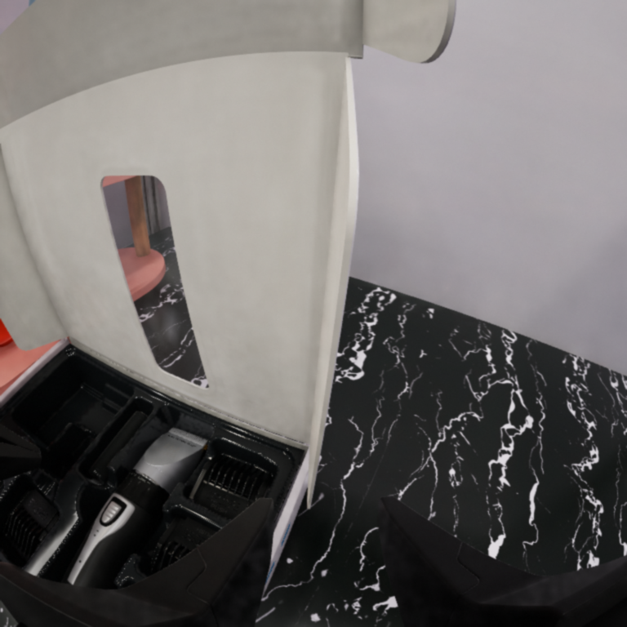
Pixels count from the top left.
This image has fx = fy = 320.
Query: What forward advance puts the fingertips level with the spot at pixel <331, 500>? Use a full sentence.
Result: In the pointing direction, the distance still to close between the jaws and the spot at pixel <331, 500> is 139 mm.
Query: For the spot at pixel <105, 578>, give the up-or-down offset from the gripper's boresight in the wrist image. Use a full sentence.
Result: Aligning the fingers with the spot at pixel <105, 578>, as seen in the wrist camera, takes a vertical move of 106 mm down.
Query: fingertip offset to the spot at pixel <202, 290> in gripper frame? Use a full sentence.
Result: The TCP reaches the spot at pixel <202, 290> after a tool-frame translation of 57 mm to the left, 71 mm up and 62 mm forward.
Query: What's the approach distance from the fingertips to the spot at pixel <105, 578>? Use a full sentence.
Result: The forward distance from the fingertips along the approach axis to the spot at pixel <105, 578> is 30 mm.
Query: quick check: the spot at pixel <331, 500> left or right of the tool tip
Use a full sentence.
Result: To center on the spot at pixel <331, 500>, the arm must translate right.
